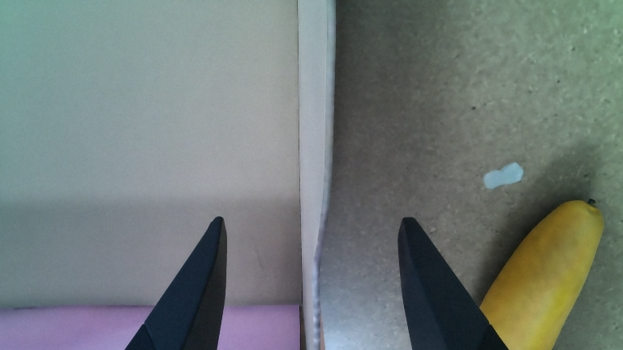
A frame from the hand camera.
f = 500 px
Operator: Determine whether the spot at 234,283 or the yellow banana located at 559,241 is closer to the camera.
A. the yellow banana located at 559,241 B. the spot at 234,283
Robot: A.
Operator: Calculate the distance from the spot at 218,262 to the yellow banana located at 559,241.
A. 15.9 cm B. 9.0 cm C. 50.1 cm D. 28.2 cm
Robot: A.
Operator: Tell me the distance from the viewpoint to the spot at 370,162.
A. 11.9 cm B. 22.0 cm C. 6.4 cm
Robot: B.
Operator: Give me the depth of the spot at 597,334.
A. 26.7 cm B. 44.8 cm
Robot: A.
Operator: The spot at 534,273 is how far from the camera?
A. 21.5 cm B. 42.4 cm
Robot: A.
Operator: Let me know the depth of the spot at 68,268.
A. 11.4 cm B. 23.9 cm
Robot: B.
